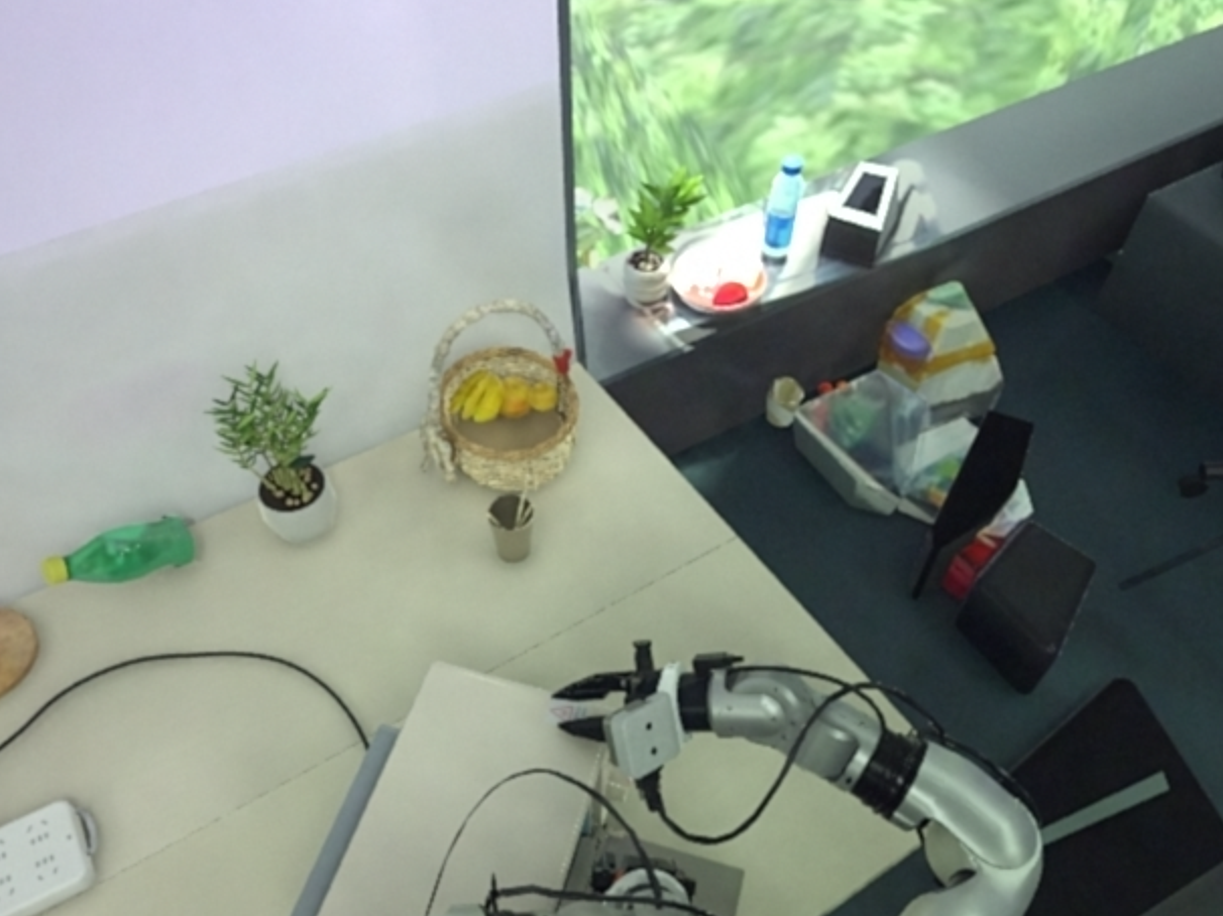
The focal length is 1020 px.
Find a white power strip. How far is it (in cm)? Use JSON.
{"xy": [55, 846], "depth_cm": 96.9}
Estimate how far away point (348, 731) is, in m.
1.07
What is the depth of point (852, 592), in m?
2.08
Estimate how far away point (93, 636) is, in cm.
114.0
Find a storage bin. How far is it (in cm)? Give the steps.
Position in the image: (864, 471)
Edge pixels: (813, 463), (898, 383)
Apparent span = sqrt((898 - 813)^2 + (463 - 383)^2) = 117 px
Physical span: about 26.6 cm
Distance from the camera = focal length * physical span / apparent span = 1020 * 26.6 / 117 = 231.9 cm
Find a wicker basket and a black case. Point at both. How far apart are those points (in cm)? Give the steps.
Wicker basket: at (485, 452), depth: about 116.0 cm
Black case: at (1024, 610), depth: about 185.2 cm
Difference across the image: about 93.7 cm
Depth difference = 185.2 - 116.0 = 69.2 cm
Straight-line distance = sqrt(difference across the image^2 + depth difference^2) = sqrt(93.7^2 + 69.2^2) = 116.5 cm
